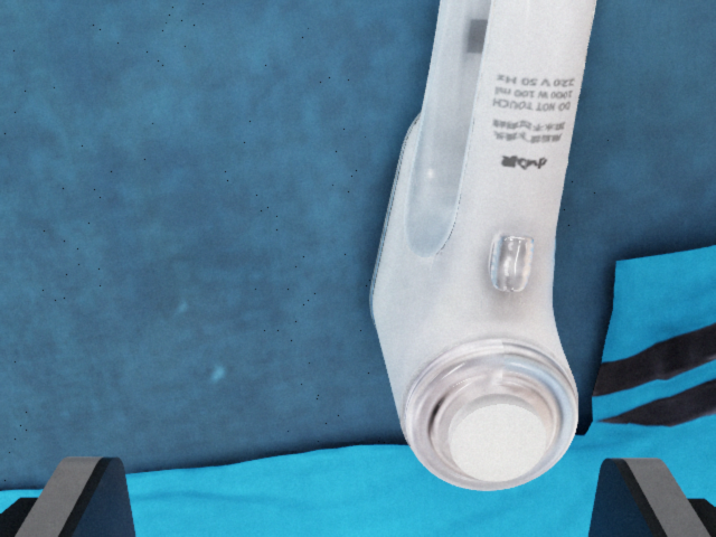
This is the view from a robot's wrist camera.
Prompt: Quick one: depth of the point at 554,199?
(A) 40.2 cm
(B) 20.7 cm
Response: (B)

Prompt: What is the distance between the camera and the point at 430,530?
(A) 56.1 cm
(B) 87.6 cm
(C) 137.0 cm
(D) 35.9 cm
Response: (D)

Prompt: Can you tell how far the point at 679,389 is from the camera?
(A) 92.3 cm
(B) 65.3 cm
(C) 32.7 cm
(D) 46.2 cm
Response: (C)

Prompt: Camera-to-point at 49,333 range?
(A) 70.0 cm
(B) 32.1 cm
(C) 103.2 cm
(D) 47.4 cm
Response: (B)

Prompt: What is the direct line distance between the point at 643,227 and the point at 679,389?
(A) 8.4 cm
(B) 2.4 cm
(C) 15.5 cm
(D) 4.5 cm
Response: (A)

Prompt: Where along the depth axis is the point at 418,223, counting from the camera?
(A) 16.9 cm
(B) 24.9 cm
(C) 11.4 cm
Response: (B)

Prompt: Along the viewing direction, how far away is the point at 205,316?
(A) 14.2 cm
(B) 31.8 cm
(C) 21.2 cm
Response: (B)

